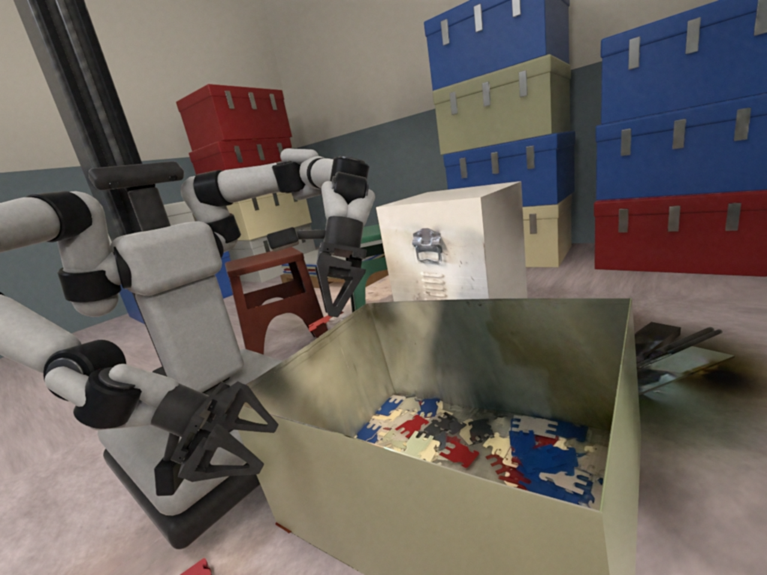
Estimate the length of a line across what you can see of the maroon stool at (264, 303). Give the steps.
Actual span: about 30.0 cm
Endpoints: (236, 310), (315, 291)
Span in pixels = sqrt((315 - 236)^2 + (310 - 291)^2) = 81 px
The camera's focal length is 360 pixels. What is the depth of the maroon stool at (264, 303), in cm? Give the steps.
Depth = focal length * actual span / span in pixels = 360 * 30.0 / 81 = 133.3 cm
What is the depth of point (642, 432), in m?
0.888
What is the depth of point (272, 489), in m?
0.739
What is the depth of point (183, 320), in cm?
85.9
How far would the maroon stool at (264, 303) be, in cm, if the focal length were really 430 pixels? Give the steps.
Depth = focal length * actual span / span in pixels = 430 * 30.0 / 81 = 159.3 cm
